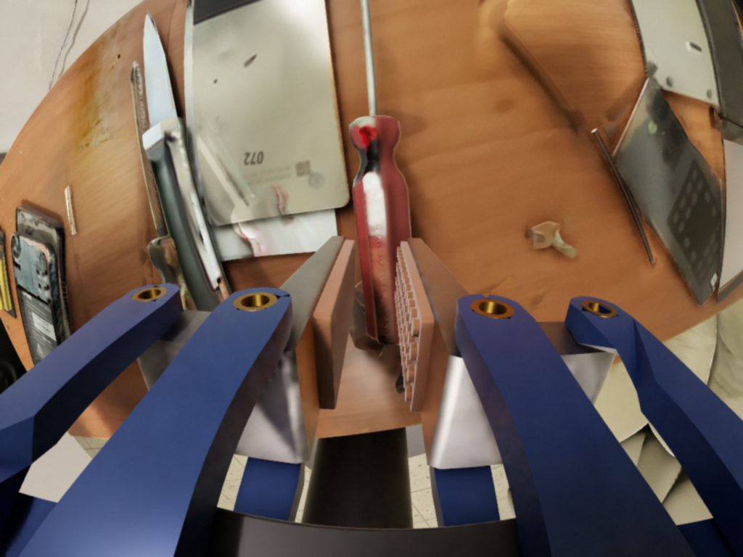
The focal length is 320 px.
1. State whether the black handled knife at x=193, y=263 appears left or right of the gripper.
Left.
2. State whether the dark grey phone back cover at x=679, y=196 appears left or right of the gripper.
Right.
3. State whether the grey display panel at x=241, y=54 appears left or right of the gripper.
Left.
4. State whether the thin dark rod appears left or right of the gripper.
Right.
